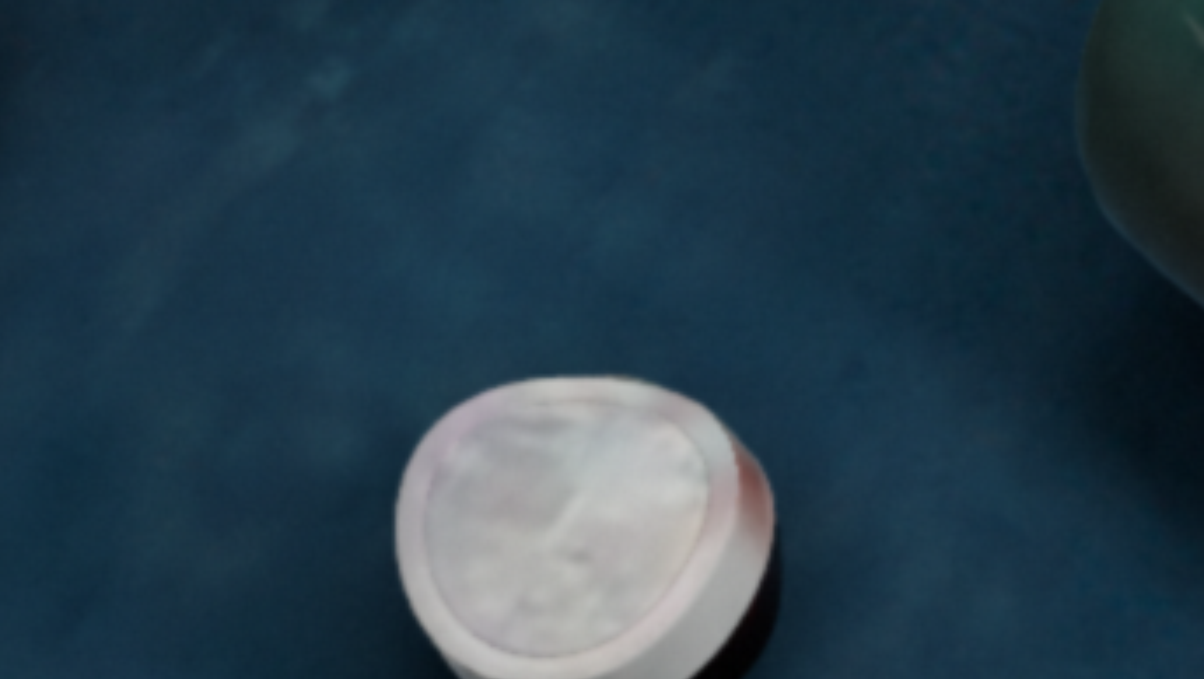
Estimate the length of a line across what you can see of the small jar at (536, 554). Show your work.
Real size ≈ 4.0 cm
Opposite edges: (395, 554), (779, 554)
Size in pixels = 779 - 395 = 384 px
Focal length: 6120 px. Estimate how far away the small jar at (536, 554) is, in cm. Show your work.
Depth = focal length × real size / size in pixels = 6120 × 4.0 / 384 = 63.8 cm
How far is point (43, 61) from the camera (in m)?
0.719
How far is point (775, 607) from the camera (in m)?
0.650
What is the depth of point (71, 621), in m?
0.675
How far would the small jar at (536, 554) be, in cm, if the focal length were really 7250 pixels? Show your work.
Depth = focal length × real size / size in pixels = 7250 × 4.0 / 384 = 75.5 cm
